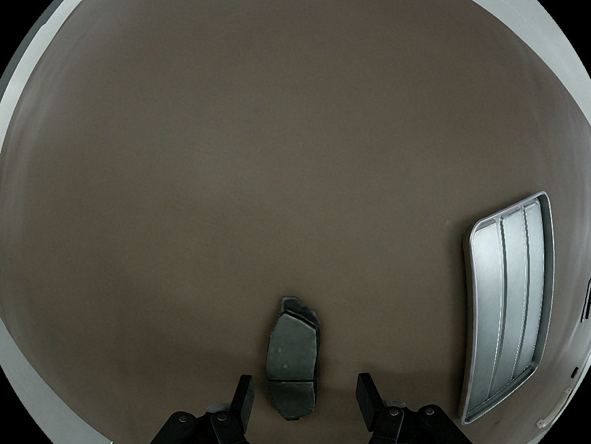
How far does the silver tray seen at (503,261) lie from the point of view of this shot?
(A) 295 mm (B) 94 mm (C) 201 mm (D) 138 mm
(D)
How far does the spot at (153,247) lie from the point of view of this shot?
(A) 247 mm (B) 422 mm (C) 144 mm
(C)
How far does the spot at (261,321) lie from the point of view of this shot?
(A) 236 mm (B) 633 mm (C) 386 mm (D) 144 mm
(D)
